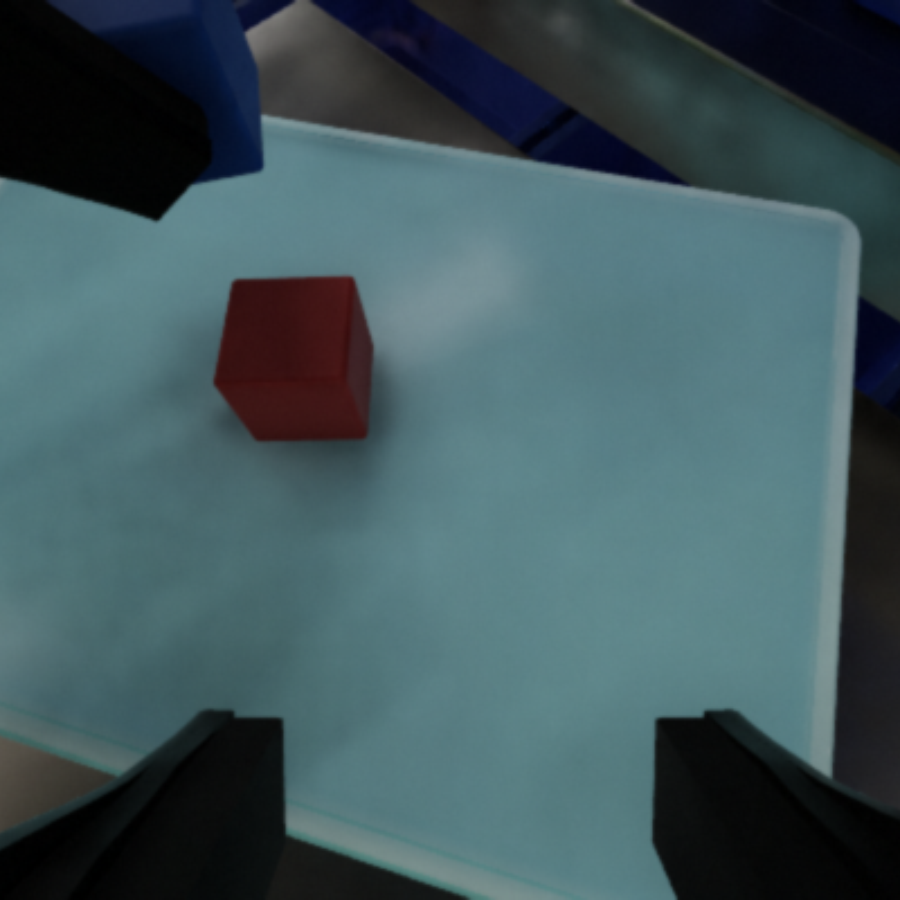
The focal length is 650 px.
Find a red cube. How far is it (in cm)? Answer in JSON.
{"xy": [295, 329], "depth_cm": 16.8}
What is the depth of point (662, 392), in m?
0.20
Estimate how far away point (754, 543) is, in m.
0.18
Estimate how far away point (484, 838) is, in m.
0.15
